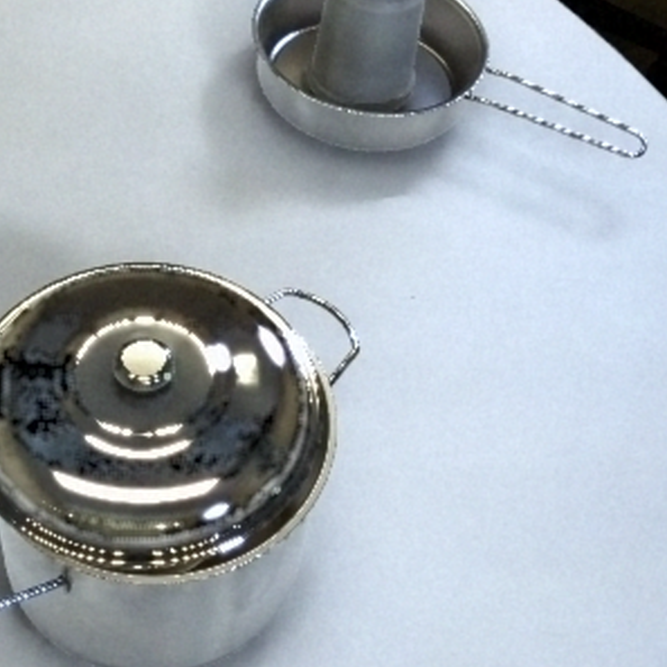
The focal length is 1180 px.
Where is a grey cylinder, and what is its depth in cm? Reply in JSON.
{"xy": [358, 1], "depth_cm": 45.4}
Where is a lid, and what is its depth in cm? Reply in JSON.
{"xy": [185, 421], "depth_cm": 29.5}
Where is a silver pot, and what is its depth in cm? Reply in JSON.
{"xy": [122, 620], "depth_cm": 30.2}
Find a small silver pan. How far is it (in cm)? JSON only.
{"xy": [443, 95], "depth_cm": 50.7}
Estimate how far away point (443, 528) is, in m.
0.374
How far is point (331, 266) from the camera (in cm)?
44.0
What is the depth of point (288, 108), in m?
0.476
